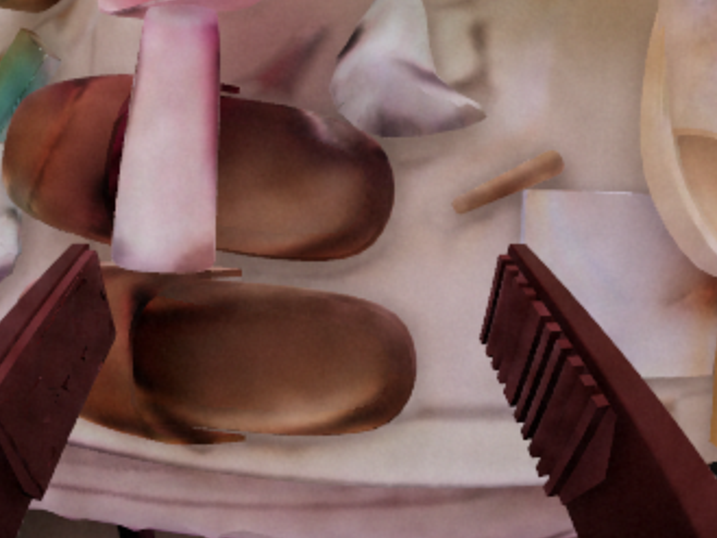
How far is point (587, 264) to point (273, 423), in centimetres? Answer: 18.6 centimetres.
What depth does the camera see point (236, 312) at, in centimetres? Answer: 25.4 centimetres.
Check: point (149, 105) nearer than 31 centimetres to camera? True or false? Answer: True.
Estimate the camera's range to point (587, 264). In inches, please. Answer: 8.9 inches.
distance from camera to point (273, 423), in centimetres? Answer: 25.4 centimetres.
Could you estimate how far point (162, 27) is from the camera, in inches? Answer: 6.4 inches.
